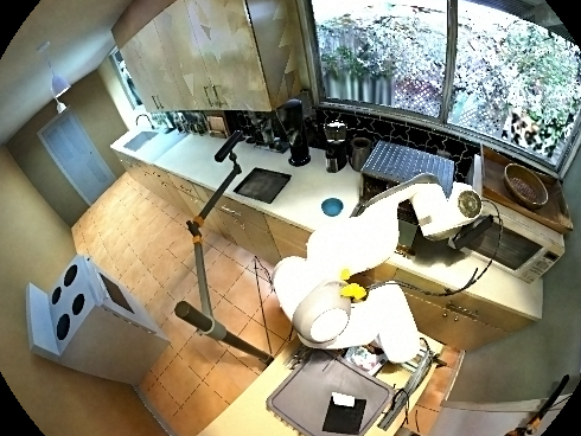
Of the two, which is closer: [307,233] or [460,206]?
[460,206]

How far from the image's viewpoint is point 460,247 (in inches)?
21.85

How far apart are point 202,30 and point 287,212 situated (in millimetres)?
1163

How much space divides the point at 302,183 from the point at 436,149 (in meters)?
0.817

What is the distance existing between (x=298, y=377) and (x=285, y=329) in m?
1.091

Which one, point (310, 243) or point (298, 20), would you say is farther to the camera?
point (298, 20)

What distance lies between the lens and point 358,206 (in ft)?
3.506

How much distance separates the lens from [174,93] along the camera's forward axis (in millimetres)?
1467

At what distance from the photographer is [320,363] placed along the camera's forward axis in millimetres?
676

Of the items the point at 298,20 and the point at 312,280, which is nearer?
the point at 312,280

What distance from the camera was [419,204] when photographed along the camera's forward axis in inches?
20.39

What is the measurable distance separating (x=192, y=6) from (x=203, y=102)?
692 mm

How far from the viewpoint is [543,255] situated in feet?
1.646

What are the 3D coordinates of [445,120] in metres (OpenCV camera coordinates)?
(0.827, -0.522, 0.948)

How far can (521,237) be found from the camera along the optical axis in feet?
1.854

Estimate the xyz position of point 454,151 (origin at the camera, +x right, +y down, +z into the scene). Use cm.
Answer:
(88.6, -36.0, 97.5)

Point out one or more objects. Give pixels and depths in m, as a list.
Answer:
- black baking tray (257, 181): 1.451 m
- coffee maker (295, 116): 1.212 m
- wooden tray (489, 162): 0.776 m
- brown round basket (527, 183): 0.640 m

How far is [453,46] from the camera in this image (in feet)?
2.120
